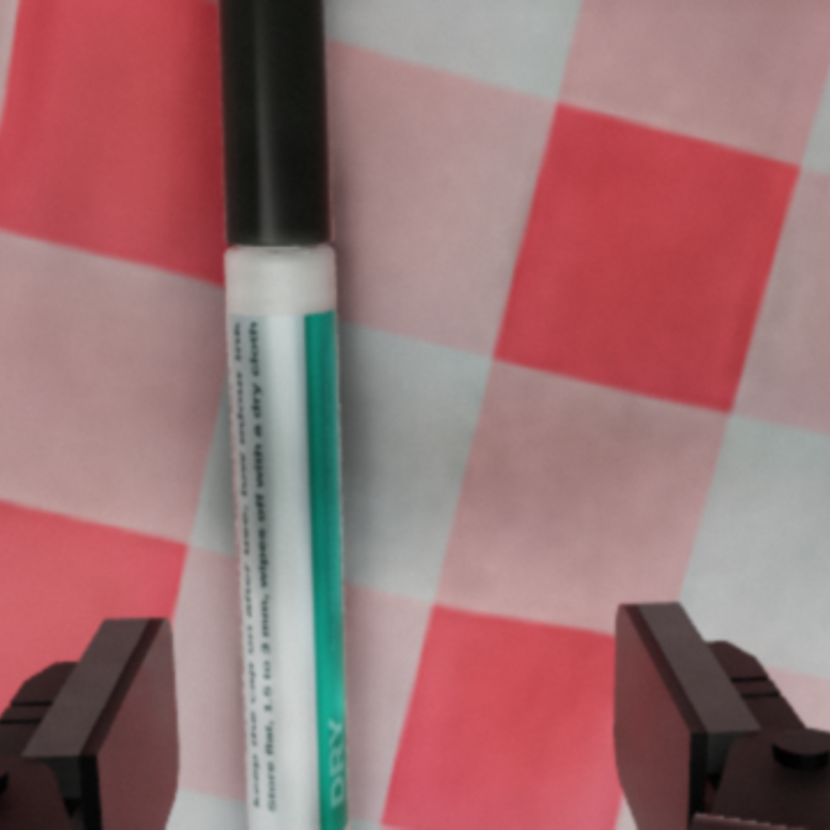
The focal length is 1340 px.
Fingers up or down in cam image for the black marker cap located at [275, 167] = Up
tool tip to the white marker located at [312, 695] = 5.6 cm
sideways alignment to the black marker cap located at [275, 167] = 1.6 cm left
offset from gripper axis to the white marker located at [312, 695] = 1.3 cm left, then 2.1 cm down
